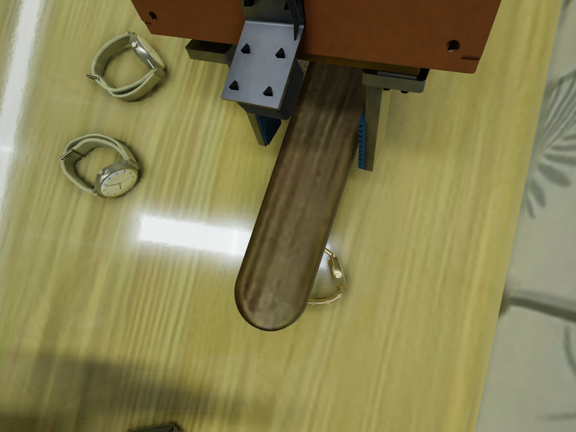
The camera is separated from the gold watch at pixel (342, 285) by 11 in.
Relative to the camera, the beige band watch at pixel (118, 174) sits at a depth of 10 in.
From the viewpoint of this photo, the spot at pixel (196, 12) is 6 in away.
From the viewpoint of this photo, the spot at pixel (275, 187) is 9 in away.
